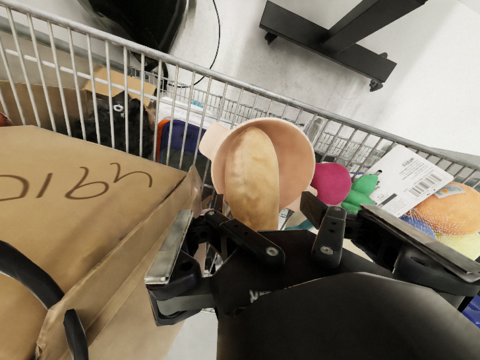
| the surface at column 277, row 146 offset from fingertips along pointing direction | 0.063 m. |
| offset to the surface at column 321, row 171, gripper frame | Right by 0.083 m, up by 0.021 m and forward by 0.034 m. |
| side shift to align with the surface at column 277, row 146 | Right by 0.032 m. |
| shift to point the jaws at the surface at column 67, row 143 | Left by 0.242 m and up by 0.055 m. |
